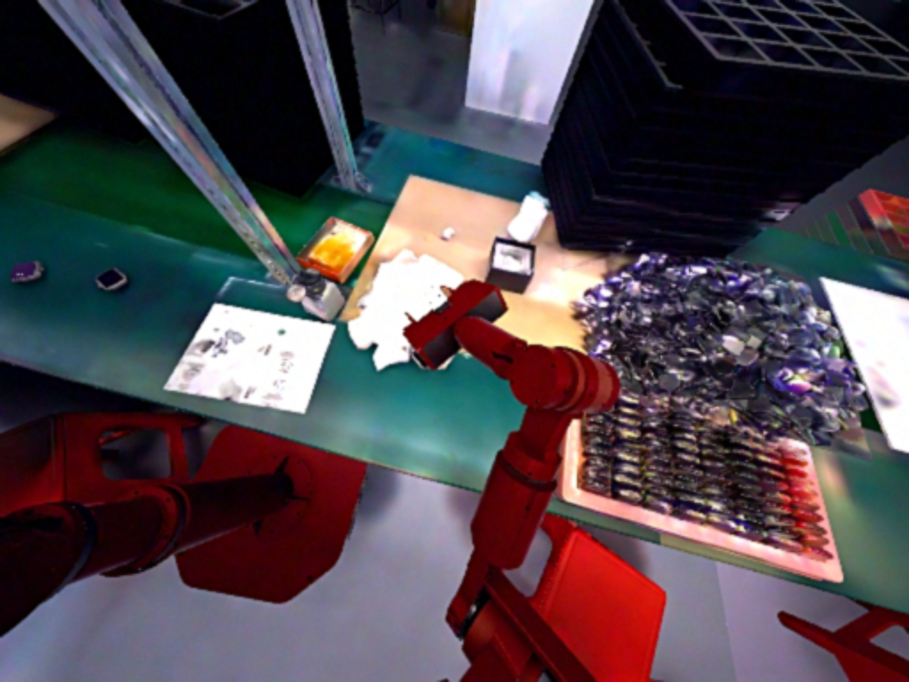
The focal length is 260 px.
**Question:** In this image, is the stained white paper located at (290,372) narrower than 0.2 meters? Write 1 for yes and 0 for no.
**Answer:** 0

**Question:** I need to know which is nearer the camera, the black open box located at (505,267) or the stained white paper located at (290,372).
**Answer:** The stained white paper is nearer the lens.

